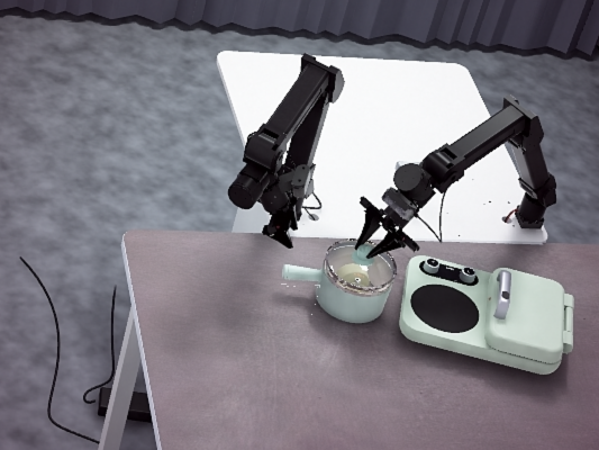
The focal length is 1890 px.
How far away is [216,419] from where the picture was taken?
3765 mm

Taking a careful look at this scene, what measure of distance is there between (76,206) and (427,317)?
1.610 meters

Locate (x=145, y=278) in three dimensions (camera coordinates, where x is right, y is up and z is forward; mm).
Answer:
(-329, -114, 4039)

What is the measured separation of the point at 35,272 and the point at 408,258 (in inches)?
49.78

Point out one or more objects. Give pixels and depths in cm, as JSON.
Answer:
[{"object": "green small pot", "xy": [346, 306], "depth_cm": 405.1}, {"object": "clear pot lid", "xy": [381, 268], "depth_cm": 405.7}, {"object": "green double cooker", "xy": [484, 324], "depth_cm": 408.8}]

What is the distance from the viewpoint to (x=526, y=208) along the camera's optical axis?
445.6cm

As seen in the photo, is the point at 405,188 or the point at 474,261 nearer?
the point at 405,188

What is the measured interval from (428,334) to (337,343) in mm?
195

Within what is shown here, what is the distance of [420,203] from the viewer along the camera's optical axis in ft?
13.210

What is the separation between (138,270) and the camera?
405.4 centimetres

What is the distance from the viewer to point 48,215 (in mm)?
5311

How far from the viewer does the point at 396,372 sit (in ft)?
13.090

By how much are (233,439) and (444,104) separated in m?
1.394

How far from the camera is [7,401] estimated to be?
472.9 centimetres

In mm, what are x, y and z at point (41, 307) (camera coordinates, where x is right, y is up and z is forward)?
(-685, -219, 5016)

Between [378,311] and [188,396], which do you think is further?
[378,311]

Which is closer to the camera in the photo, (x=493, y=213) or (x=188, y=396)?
(x=188, y=396)

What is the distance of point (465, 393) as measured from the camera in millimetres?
3991
